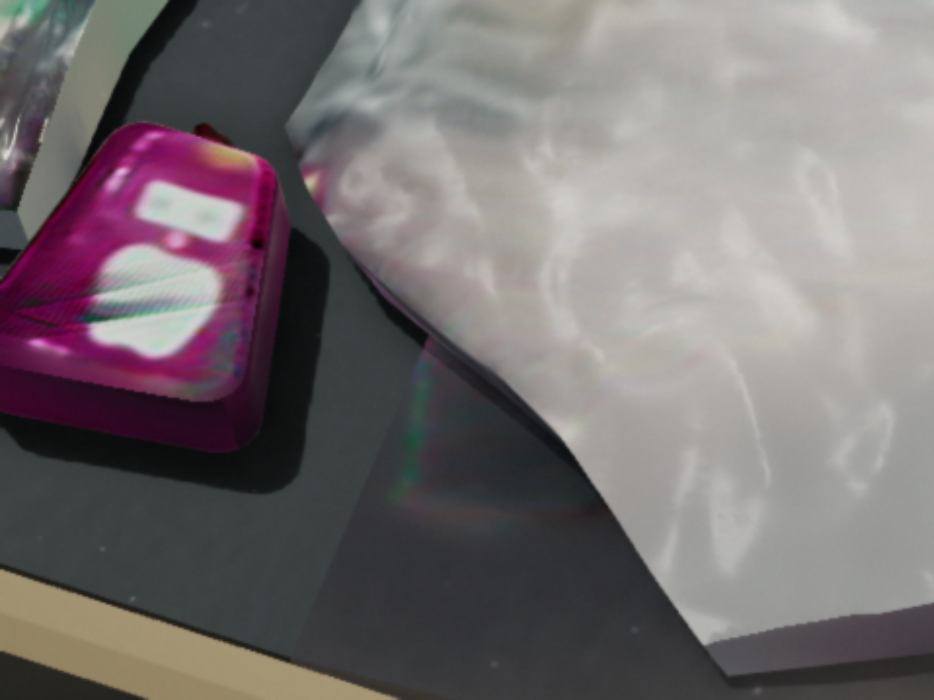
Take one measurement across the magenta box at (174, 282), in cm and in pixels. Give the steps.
Real span ≈ 8.2 cm
Edges: (15, 258), (280, 298)
Span in the image = sqrt((280 - 15)^2 + (298 - 258)^2) = 268 px
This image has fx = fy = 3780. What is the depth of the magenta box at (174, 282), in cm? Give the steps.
Distance = focal length * real span / span in the image = 3780 * 8.2 / 268 = 115.7 cm
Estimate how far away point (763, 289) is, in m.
1.155
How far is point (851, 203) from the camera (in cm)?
116.7
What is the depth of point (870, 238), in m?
1.161
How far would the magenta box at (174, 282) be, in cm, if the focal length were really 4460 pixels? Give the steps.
Distance = focal length * real span / span in the image = 4460 * 8.2 / 268 = 136.5 cm
